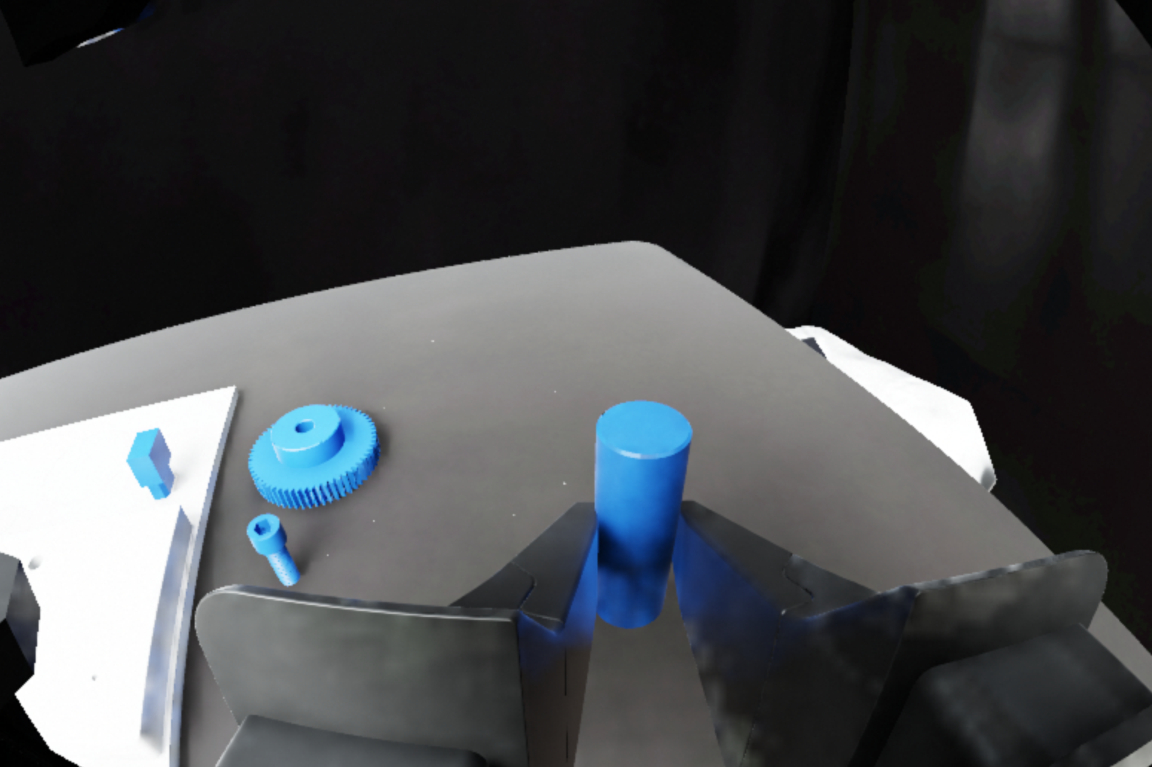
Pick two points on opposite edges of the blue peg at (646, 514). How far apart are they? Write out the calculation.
Physical span ≈ 1.5 cm
Opposite edges: (597, 513), (679, 516)
Apparent span = √((679 − 597)² + (516 − 513)²) = 82 px
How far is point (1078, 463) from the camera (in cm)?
56.5
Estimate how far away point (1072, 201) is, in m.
0.504
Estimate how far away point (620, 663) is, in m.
0.159
